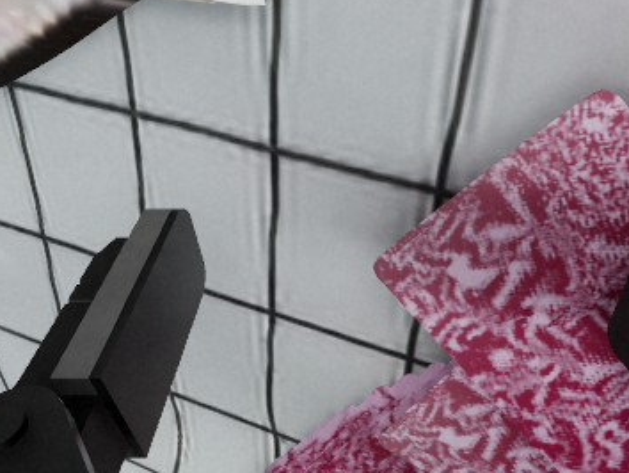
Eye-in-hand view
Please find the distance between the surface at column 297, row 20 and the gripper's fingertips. 4.7 cm
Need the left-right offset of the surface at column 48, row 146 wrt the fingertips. left by 9.5 cm
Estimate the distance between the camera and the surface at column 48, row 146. 13.9 cm
